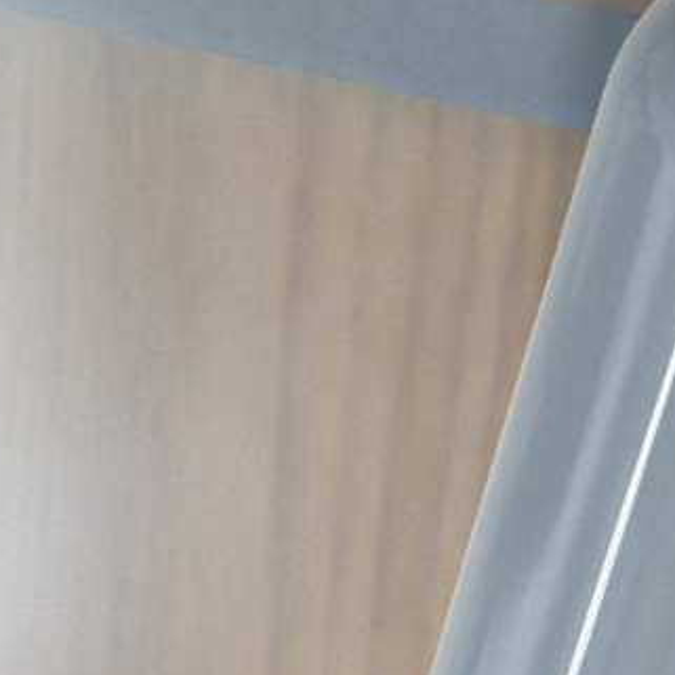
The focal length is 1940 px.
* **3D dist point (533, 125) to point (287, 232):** 0.045 metres
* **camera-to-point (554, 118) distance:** 0.266 metres
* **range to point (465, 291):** 0.280 metres
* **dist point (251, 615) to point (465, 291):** 0.071 metres
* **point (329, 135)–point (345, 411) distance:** 0.042 metres
